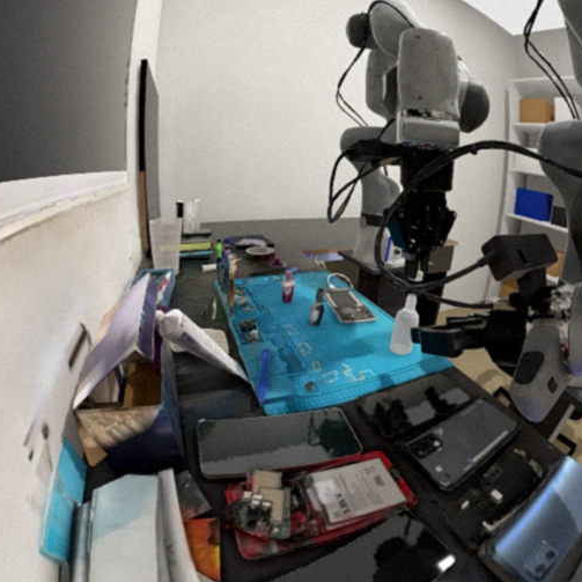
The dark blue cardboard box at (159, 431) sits 9.2 in from the camera.
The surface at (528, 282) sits 9.2 in from the camera.
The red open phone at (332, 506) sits 8.7 in from the camera.
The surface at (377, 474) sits 9.9 in from the camera.
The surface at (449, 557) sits 6.3 in from the camera.
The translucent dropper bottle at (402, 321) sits 17.2 in from the camera.
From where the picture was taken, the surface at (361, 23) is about 20.6 in away.
